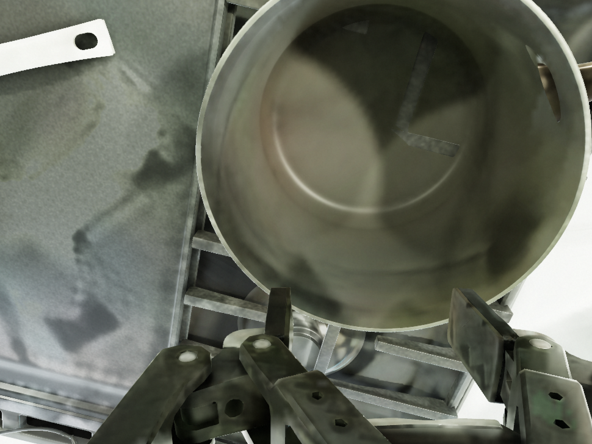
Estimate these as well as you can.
The distance from the white ladle at (18, 61) to the pot at (516, 174) is 0.314 m.
The segment joining the spot at (7, 415) and the spot at (175, 338) has a length of 0.234 m.
The white ladle at (18, 61) appears at a camera distance of 0.292 m.
